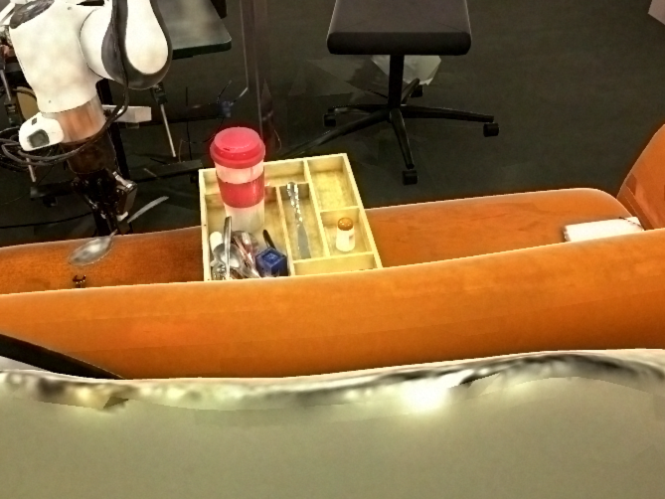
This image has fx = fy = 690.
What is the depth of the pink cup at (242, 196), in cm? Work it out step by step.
Real span ≈ 7.7 cm
Edge pixels: (221, 197), (264, 195)
Apparent span = √((264 - 221)² + (197 - 195)²) = 43 px
Distance from the camera = focal length · real span / apparent span = 690 · 7.7 / 43 = 123.6 cm
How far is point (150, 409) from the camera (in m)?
0.531
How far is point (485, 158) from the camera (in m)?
2.548
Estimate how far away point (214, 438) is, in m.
0.528
